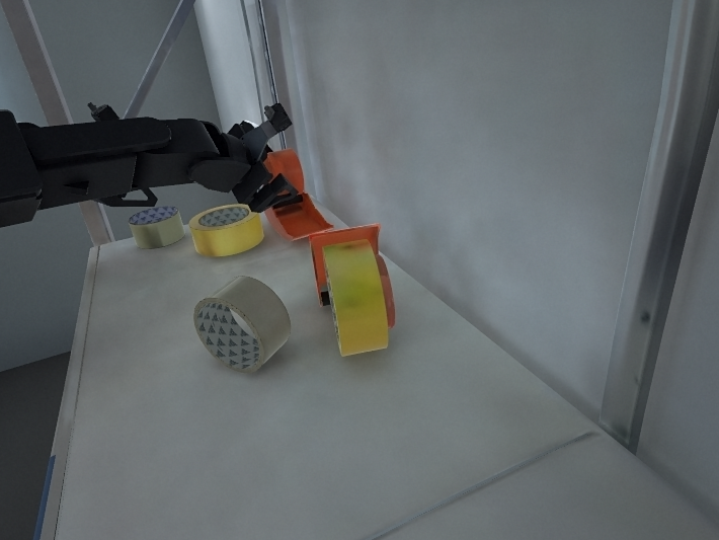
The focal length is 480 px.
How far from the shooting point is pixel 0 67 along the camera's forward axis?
5.785 feet

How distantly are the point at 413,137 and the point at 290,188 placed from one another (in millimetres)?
226

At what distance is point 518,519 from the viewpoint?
1.055 ft

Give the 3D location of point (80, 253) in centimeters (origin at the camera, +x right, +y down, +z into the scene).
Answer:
(-124.3, -7.3, 212.9)

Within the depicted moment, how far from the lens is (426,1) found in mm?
466

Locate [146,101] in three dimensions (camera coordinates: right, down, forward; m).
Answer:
(-0.894, -0.706, 1.998)

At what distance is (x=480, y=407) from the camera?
0.412 m

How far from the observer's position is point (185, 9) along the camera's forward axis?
76.4cm

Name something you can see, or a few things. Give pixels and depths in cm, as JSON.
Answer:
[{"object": "yellow tape roll", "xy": [345, 275], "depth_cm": 43.4}, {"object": "beige tape roll", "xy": [209, 322], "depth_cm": 49.7}]

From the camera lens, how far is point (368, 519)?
1.091 feet

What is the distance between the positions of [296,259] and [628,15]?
0.508 meters

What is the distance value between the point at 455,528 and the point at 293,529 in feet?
0.358

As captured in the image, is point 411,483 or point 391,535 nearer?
point 391,535

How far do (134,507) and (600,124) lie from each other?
0.432 metres

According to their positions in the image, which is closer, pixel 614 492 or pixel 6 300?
pixel 614 492

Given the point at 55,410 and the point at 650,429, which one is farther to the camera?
the point at 55,410

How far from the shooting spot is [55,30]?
1785mm

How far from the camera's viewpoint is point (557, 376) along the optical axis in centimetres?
44.3
